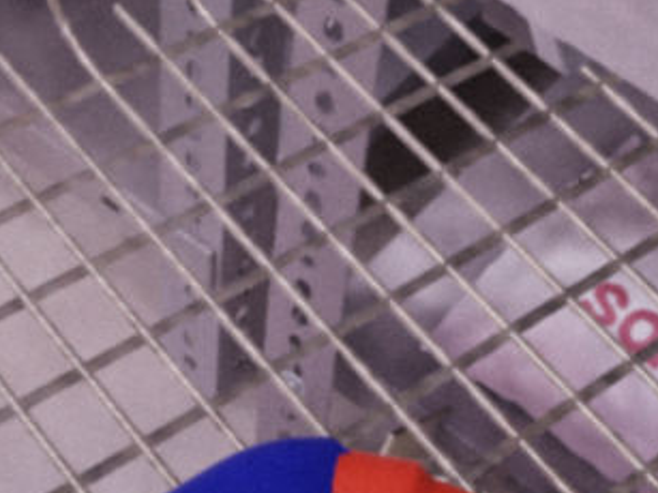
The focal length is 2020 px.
(1) Please report the distance between the lens and pixel 73,461. I need it in inches.
Solution: approximately 38.0 inches
(2) As seen in the photo, which lies farther from the camera: pixel 213,429 or pixel 633,367?
Solution: pixel 213,429
(3) What's the camera's distance to pixel 641,476 (inches)?
Solution: approximately 18.4 inches
(4) Estimate the distance that separates pixel 73,461 and pixel 455,56. I need it in inches.
Solution: approximately 10.7 inches
(5) For this image, determine the depth of pixel 419,487. I need it in inches.
Solution: approximately 16.7 inches
